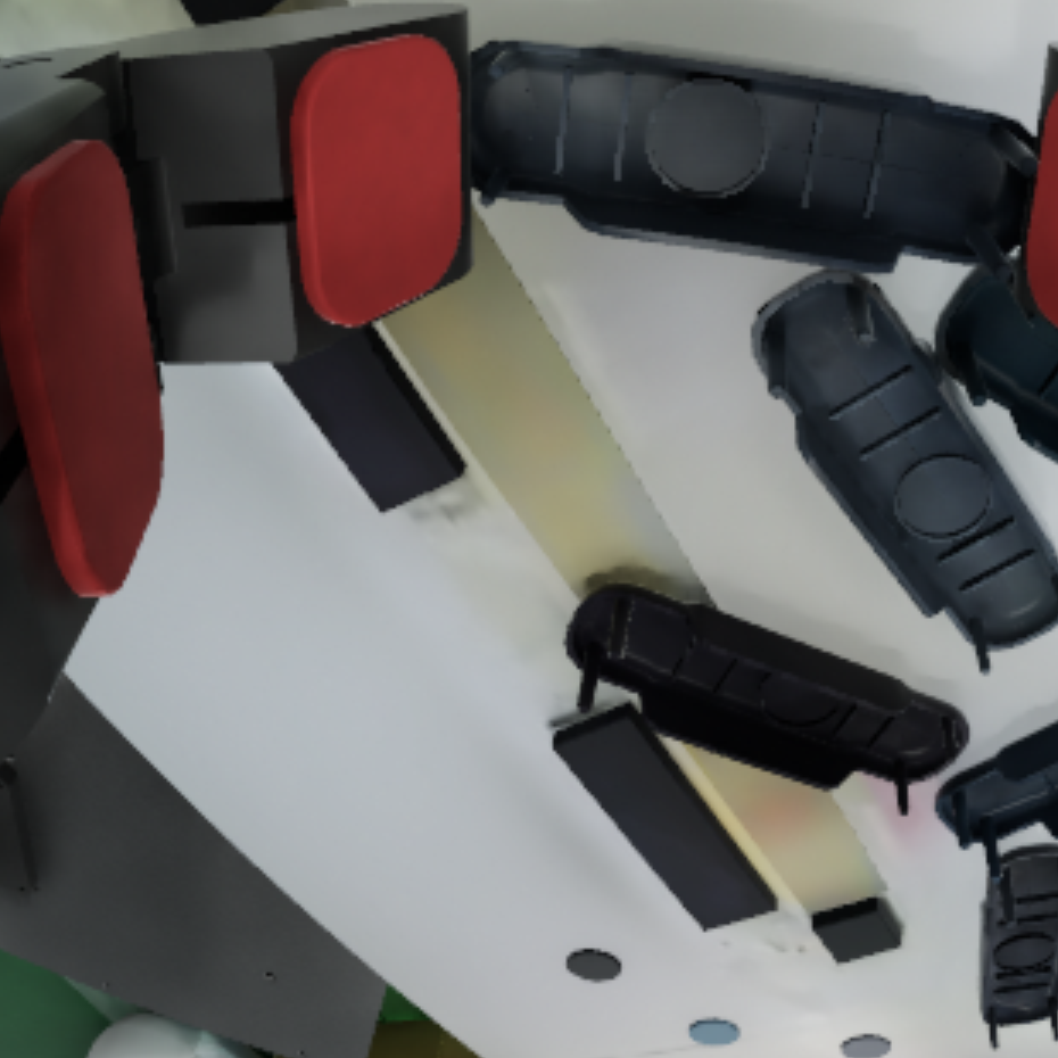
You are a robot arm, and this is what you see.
Width across the dark housing at (1005,592), please. Measure in cm. Round it. Return JSON.
Answer: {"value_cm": 3}
What is the distance between the camera and the long flat tan strip at (510,435)? Measure in cm. Round it. Return JSON.
Answer: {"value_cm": 20}
Along the viewing direction, how far away is the dark housing at (1005,592)? Measure in cm. Round it. Return JSON.
Answer: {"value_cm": 21}
